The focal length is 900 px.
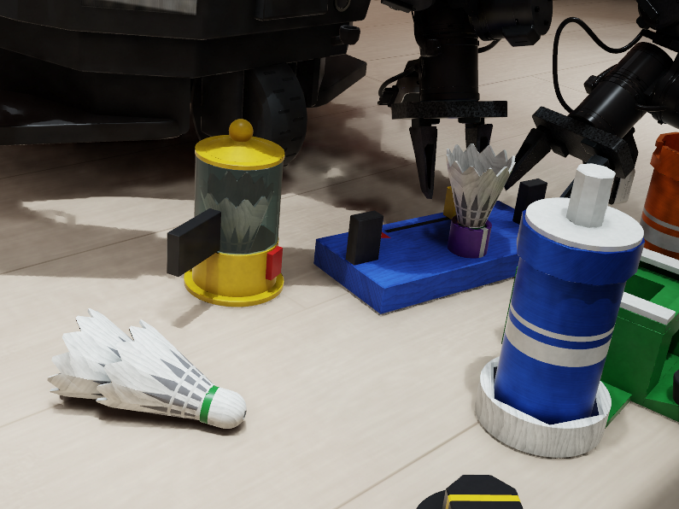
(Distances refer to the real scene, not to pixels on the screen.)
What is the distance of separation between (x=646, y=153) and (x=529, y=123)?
0.582ft

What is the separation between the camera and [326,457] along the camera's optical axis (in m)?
0.603

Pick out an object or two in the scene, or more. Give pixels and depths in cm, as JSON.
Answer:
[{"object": "white stopper", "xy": [596, 228], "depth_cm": 58.3}, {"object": "blue rectangular board", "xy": [432, 269], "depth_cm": 80.7}, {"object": "shuttlecock", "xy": [149, 386], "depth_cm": 60.1}, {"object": "yellow lidded container", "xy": [228, 250], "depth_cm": 75.5}, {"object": "green wheeled block", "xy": [665, 318], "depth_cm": 65.5}, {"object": "blue tube", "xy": [548, 344], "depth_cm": 59.7}]

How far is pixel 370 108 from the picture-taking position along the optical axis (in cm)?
133.3

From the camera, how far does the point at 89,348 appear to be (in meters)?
0.607

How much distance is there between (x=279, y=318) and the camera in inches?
29.94

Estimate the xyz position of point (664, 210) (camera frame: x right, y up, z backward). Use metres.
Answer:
(0.287, 0.039, -0.784)

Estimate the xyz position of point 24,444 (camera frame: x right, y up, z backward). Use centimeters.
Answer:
(-20.3, -12.3, -58.9)

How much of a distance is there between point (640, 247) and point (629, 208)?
0.515 meters

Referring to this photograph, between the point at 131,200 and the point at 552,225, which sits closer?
the point at 552,225

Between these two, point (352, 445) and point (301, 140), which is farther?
point (301, 140)

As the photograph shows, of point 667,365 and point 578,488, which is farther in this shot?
point 667,365

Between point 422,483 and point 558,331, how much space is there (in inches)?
5.29

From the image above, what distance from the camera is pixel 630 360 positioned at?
0.682 metres

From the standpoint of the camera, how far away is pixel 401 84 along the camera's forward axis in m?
0.953

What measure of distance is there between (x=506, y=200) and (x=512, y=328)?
0.456 m

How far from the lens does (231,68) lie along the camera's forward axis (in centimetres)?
92.2

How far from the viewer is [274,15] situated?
0.893 m
